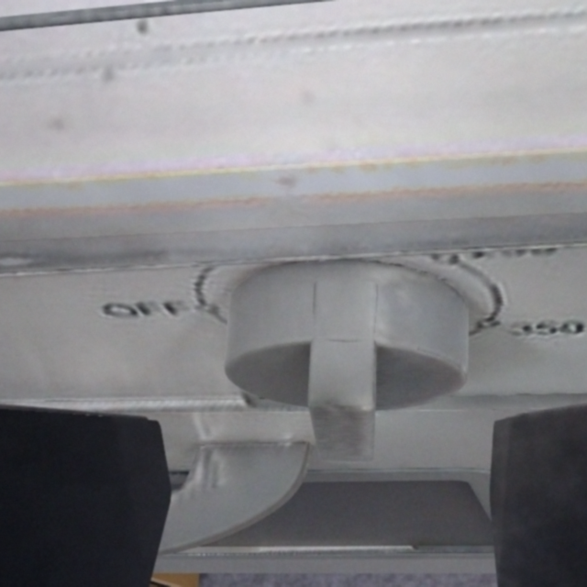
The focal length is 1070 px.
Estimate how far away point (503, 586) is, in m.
0.11
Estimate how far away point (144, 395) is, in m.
0.24
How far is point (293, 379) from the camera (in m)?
0.18
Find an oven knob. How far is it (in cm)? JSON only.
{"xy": [393, 326], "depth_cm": 16.2}
